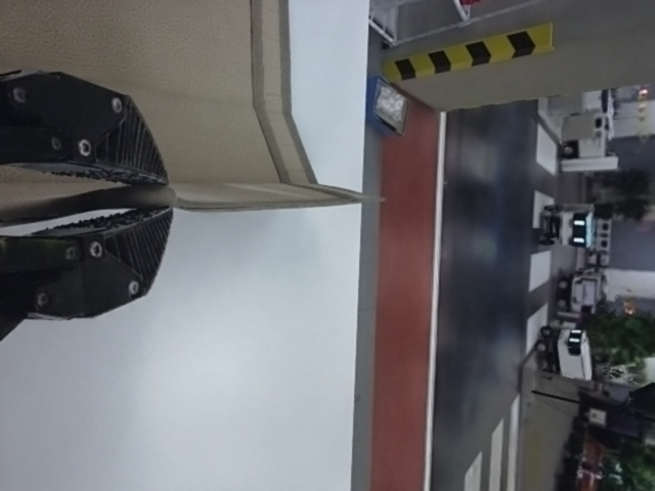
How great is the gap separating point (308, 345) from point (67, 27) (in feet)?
1.278

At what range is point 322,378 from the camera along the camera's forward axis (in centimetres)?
54.8

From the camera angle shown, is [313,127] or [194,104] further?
[313,127]

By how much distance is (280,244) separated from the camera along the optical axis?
468mm

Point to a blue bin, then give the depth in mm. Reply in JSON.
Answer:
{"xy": [373, 106], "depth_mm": 2054}

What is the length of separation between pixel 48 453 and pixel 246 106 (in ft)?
1.054

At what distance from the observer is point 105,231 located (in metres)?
0.135

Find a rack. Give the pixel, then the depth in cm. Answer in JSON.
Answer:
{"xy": [375, 8], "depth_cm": 182.2}

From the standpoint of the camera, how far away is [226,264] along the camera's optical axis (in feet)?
1.335

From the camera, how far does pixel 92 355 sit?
30.9cm

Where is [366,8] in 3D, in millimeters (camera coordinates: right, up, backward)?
(55, 328, -583)

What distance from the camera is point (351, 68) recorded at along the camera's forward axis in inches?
22.07

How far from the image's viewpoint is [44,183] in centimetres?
23.6

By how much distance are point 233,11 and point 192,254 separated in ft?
0.745

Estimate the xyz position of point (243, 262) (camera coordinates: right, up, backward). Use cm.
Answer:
(-8.5, -1.7, -42.4)

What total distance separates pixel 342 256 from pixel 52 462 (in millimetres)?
373

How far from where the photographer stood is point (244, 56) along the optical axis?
1.320 feet

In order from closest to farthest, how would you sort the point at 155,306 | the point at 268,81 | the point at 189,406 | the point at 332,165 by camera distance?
1. the point at 155,306
2. the point at 189,406
3. the point at 268,81
4. the point at 332,165

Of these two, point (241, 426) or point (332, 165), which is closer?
point (241, 426)
